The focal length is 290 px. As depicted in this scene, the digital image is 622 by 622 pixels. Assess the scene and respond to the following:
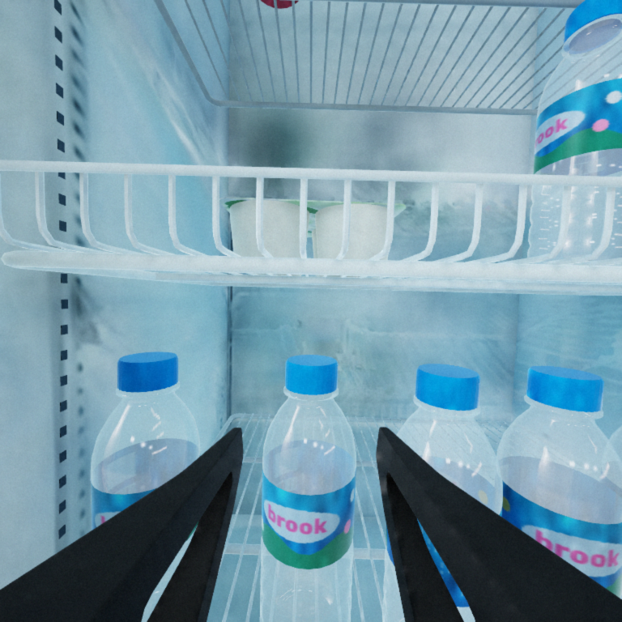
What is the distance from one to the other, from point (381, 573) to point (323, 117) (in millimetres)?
736

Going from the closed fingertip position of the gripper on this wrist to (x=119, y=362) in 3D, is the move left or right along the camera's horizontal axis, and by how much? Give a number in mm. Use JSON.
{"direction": "left", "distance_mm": 101}

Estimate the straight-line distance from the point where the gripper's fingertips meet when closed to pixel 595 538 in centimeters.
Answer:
14.1

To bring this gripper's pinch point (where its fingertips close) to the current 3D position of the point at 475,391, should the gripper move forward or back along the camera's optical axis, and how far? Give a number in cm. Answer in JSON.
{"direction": "forward", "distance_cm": 3.0}

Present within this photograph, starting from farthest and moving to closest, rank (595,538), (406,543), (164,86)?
(164,86) → (595,538) → (406,543)

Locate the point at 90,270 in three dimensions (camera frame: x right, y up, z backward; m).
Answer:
(-0.128, 0.024, -0.168)

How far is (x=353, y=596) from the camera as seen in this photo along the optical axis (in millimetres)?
398

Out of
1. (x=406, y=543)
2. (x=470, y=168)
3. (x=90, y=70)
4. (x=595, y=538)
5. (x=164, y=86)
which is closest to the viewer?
(x=406, y=543)

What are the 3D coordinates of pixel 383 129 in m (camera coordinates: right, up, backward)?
(0.126, 0.316, -0.502)

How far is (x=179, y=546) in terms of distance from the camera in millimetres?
62

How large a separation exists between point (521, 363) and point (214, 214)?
59.0cm

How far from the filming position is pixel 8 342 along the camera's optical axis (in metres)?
0.144

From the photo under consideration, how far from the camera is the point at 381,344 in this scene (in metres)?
0.523

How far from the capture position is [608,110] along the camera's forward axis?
16.8 cm

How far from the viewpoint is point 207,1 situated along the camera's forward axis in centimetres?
39.1

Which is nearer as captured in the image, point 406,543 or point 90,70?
point 406,543

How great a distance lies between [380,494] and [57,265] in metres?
0.602

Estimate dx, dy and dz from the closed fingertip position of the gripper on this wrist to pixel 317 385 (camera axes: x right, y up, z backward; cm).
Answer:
(0.4, 1.0, -4.4)

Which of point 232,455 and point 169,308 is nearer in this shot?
point 232,455

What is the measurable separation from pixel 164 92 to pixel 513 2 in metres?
0.312

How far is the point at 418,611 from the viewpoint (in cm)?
7.2

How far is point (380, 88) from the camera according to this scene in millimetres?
498

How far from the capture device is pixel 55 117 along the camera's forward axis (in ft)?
0.548

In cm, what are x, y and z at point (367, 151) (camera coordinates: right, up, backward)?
(9.8, 27.9, -50.4)

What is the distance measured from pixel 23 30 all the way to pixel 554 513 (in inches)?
13.98

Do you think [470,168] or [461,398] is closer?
[461,398]

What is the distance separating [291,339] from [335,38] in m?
0.524
